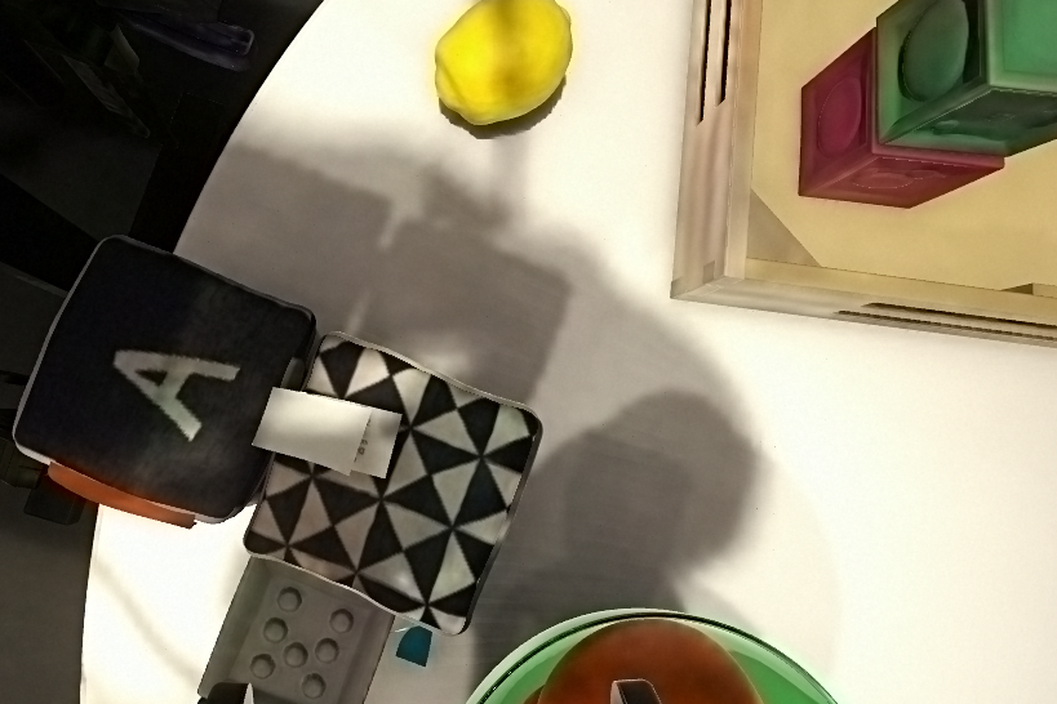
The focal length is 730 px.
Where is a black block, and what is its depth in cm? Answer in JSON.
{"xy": [207, 409], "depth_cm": 23.5}
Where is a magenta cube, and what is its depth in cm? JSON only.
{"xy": [847, 108], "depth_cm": 30.7}
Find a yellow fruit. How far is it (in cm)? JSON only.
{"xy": [473, 59], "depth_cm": 29.2}
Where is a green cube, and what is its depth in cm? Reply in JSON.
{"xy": [940, 71], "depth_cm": 25.6}
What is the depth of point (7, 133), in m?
1.068
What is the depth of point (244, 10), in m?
1.109
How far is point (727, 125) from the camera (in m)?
0.295
